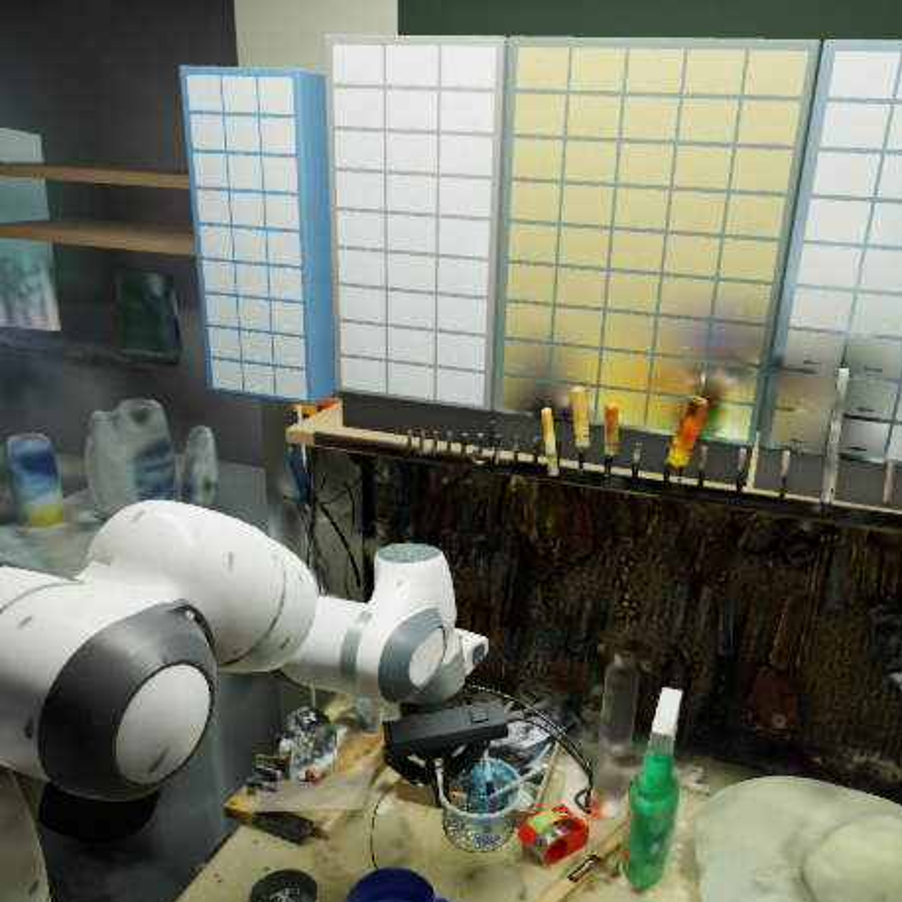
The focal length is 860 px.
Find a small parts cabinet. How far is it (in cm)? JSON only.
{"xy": [420, 109], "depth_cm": 98.5}
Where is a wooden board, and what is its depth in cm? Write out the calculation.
Location: (318, 818)
Edge pixels: (226, 803), (336, 830)
Apparent size = √((336 - 226)² + (830 - 803)²) = 113 px
Real size ≈ 16.3 cm
Depth = focal length · real size / apparent size = 860 · 16.3 / 113 = 124.1 cm
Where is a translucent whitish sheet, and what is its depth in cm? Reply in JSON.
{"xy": [312, 782], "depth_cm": 123.4}
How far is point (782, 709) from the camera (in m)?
1.285
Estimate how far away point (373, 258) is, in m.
1.065
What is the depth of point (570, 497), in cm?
129.0
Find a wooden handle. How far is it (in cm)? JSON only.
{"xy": [599, 855], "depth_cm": 115.3}
